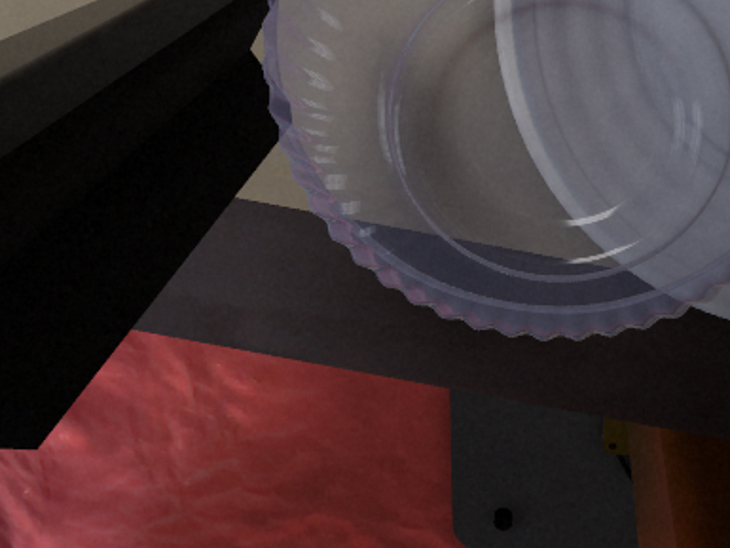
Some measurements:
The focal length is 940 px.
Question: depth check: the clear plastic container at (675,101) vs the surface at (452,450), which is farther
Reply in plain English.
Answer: Probably the surface at (452,450).

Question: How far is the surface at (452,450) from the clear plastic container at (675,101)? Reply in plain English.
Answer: I'd say 72.2 centimeters.

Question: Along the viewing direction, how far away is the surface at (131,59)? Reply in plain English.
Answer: The camera is 8.3 centimeters from the surface at (131,59).

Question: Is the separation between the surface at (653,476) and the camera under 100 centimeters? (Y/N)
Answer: Y

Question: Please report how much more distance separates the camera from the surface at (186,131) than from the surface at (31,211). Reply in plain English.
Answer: That's about 3.0 centimeters.

